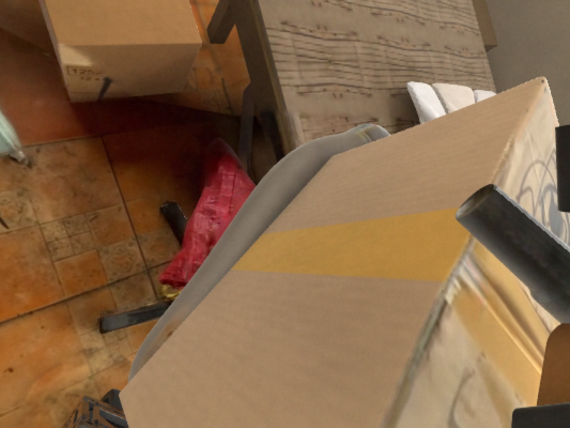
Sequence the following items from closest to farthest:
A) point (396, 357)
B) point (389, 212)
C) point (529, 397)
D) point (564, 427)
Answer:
point (564, 427), point (396, 357), point (529, 397), point (389, 212)

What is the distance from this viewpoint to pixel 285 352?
0.161 m

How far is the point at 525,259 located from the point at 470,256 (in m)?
0.056

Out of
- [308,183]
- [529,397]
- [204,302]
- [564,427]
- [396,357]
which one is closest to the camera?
[564,427]

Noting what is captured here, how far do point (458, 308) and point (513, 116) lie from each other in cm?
13.0

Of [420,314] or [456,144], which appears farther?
[456,144]

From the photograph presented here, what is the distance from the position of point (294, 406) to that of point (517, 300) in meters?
0.116

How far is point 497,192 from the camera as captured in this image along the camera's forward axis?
0.086 meters

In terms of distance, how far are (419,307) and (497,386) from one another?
0.179ft

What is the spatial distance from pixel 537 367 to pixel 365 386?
10.6 centimetres

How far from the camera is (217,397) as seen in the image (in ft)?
0.554

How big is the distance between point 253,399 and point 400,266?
0.090 meters

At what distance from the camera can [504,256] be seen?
8.8 cm

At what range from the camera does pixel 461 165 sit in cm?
18.8

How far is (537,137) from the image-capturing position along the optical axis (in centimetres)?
19.5

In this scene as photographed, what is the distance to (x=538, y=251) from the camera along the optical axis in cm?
8.4

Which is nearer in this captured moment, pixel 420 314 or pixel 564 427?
pixel 564 427

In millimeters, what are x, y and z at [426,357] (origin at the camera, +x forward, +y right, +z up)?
(117, 50, -51)

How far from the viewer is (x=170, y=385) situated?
8.28 inches

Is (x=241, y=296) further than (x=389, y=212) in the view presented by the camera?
Yes

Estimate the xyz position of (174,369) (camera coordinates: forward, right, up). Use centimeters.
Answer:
(22.3, -7.3, -10.3)

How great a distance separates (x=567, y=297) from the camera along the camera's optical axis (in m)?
0.083

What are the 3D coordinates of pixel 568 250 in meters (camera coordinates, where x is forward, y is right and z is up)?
(0.084, 0.073, -0.010)
